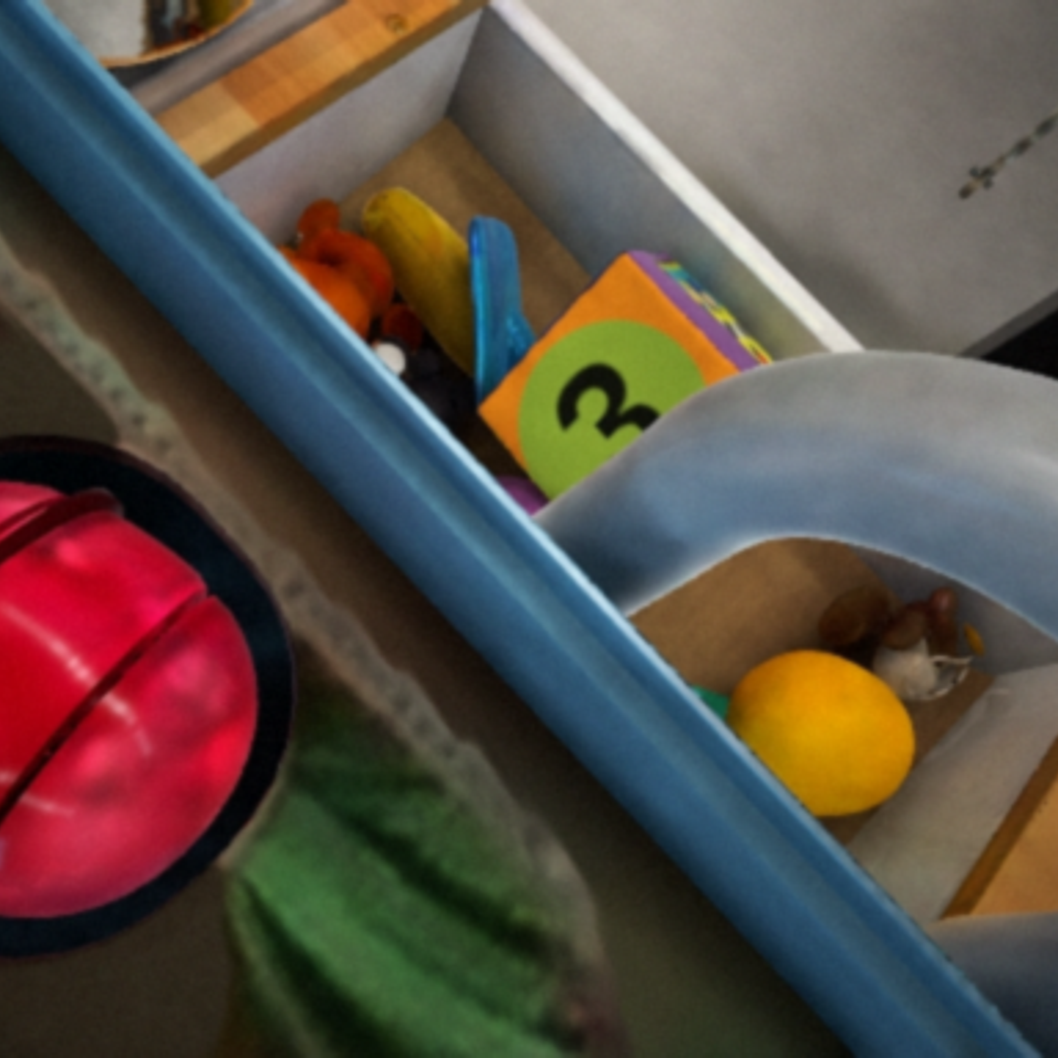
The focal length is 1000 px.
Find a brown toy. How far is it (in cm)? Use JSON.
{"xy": [918, 659], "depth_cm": 37.4}
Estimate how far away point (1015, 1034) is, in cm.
11.0
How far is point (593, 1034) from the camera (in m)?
0.124
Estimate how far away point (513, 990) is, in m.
0.123
